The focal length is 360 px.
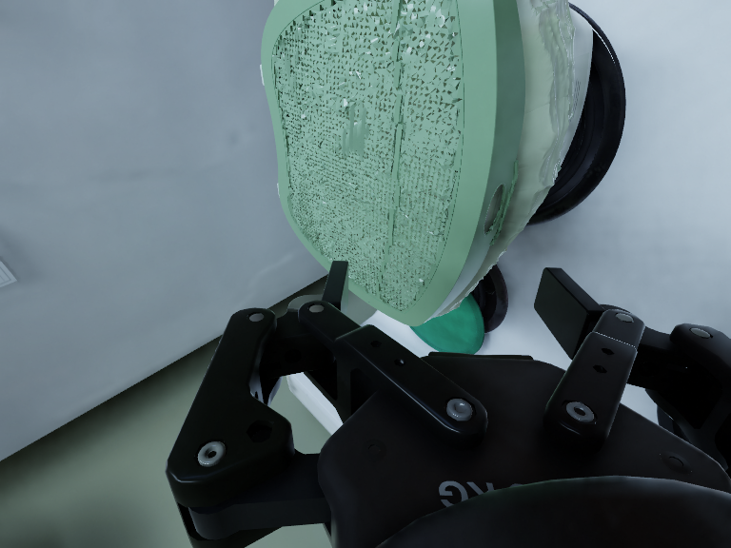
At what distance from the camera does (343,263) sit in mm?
154

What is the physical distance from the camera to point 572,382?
0.083 meters

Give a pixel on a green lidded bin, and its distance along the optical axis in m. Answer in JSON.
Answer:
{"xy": [501, 133], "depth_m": 0.204}

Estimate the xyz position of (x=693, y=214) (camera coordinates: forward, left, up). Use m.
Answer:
(0.326, -0.296, 0.054)

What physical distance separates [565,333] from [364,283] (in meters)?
0.218

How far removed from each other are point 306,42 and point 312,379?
229mm

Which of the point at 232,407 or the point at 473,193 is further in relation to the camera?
the point at 473,193

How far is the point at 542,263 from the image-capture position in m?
0.457

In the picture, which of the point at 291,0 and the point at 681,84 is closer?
the point at 291,0

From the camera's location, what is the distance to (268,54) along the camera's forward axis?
27.8 centimetres

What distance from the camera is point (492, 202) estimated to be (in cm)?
24.4

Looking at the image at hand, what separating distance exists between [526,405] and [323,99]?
24.1 cm

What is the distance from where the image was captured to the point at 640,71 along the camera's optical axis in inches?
12.20

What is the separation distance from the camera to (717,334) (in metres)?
0.108

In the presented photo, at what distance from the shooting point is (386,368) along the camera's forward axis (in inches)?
3.39

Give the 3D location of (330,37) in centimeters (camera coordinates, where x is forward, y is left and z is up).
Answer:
(23.1, 2.2, 15.1)

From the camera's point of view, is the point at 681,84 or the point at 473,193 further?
the point at 681,84

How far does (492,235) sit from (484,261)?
34 mm
